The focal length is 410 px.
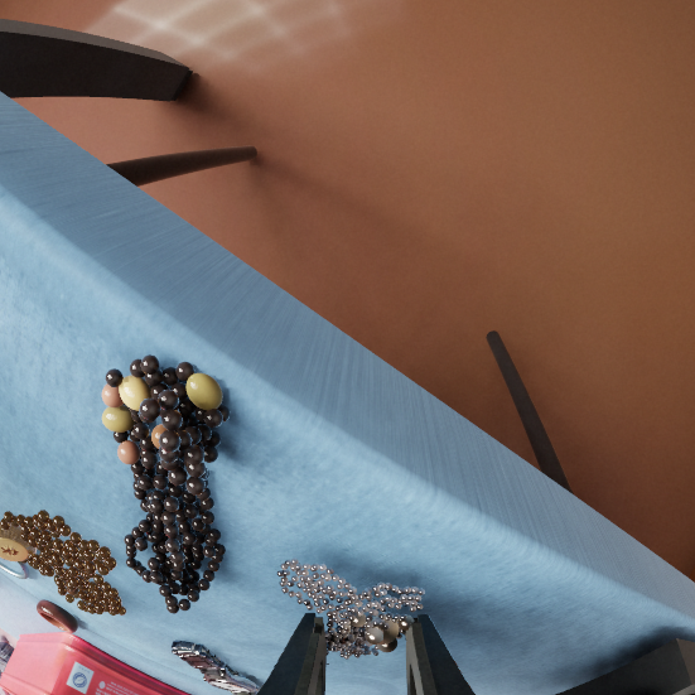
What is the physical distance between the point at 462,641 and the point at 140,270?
165 mm

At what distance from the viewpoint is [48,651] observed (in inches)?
7.87

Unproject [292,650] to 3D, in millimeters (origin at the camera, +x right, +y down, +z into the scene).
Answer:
(-13, 68, 75)

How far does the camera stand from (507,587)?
0.345ft

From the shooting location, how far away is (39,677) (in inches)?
6.85

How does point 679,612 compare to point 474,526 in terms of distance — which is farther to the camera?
point 679,612

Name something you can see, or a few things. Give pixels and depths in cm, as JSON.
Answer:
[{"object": "black bead necklace", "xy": [158, 521], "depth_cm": 9.4}, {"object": "beaded necklace", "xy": [385, 628], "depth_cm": 8.7}]

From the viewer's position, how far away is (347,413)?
0.300 ft

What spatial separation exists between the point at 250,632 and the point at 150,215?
0.157 metres

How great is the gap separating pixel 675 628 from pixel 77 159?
12.98 inches

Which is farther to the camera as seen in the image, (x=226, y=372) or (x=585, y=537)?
(x=585, y=537)

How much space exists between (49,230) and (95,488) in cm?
7.4

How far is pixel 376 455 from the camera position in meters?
0.086

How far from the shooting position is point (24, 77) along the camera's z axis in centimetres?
21.2

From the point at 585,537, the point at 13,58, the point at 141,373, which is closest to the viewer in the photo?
the point at 141,373

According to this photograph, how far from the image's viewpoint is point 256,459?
0.281ft

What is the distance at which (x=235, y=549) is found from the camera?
0.344 ft

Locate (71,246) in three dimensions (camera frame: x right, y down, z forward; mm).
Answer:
(-56, -20, 69)
